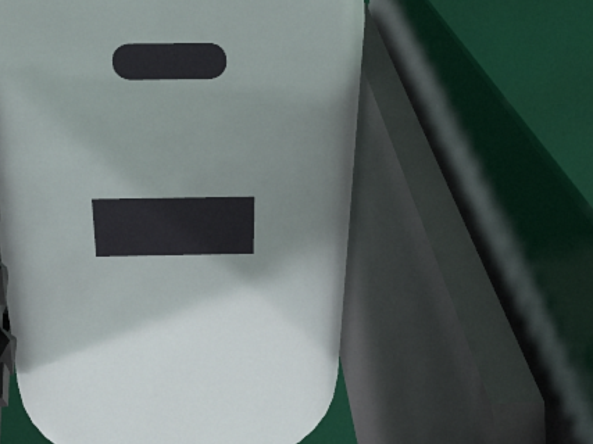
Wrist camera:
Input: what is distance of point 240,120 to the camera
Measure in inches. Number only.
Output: 2.9
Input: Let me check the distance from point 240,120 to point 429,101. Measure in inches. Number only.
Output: 0.5
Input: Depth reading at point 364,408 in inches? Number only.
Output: 2.9
